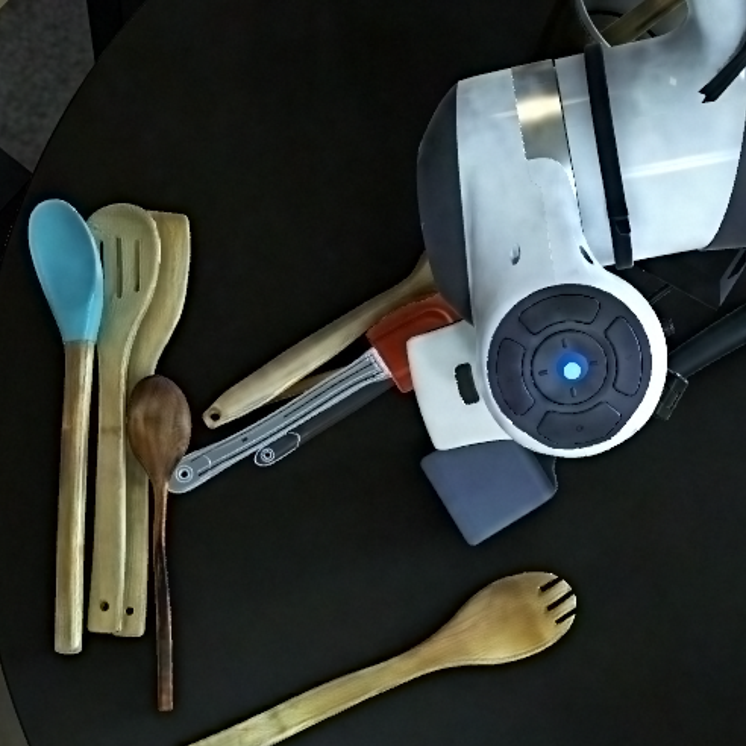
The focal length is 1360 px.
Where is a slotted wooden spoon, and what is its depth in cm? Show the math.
Location: (109, 575)
Edges: (123, 203), (124, 557)
Apparent size = √((124 − 123)² + (557 − 203)²) = 354 px
Physical size ≈ 25.1 cm
Depth = focal length × physical size ÷ apparent size = 1360 × 25.1 ÷ 354 = 96.4 cm
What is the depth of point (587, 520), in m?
0.99
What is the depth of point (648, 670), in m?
0.98
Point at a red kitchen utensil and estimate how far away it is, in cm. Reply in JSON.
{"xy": [381, 335], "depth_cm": 95.9}
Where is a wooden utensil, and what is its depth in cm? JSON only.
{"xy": [520, 631], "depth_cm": 96.6}
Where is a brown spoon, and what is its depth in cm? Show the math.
Location: (159, 416)
Edges: (158, 374), (158, 706)
Apparent size = 706 − 374 = 332 px
Physical size ≈ 22.6 cm
Depth = focal length × physical size ÷ apparent size = 1360 × 22.6 ÷ 332 = 92.6 cm
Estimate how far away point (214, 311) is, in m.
0.97
